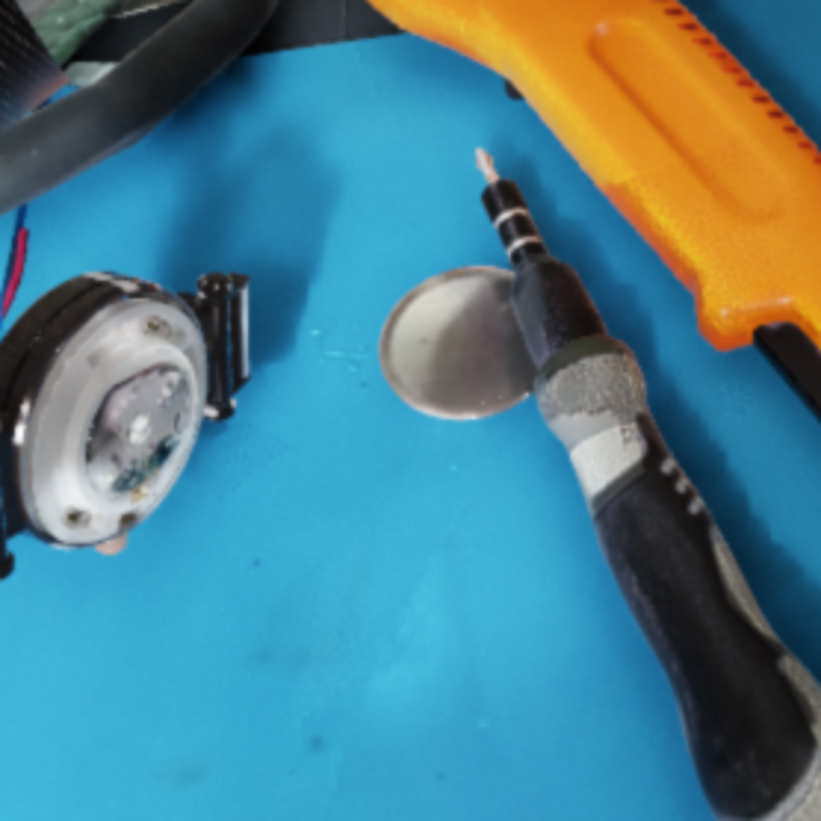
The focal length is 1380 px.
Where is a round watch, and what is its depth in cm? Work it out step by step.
Pixel: (93, 473)
Edge pixels: (66, 542), (162, 304)
Size in pixels = sqrt((162 - 66)^2 + (542 - 304)^2) = 257 px
Actual size ≈ 3.1 cm
Depth = focal length * actual size / size in pixels = 1380 * 3.1 / 257 = 16.6 cm
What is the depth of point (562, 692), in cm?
17.8
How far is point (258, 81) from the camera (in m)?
0.258
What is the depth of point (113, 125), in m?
0.234
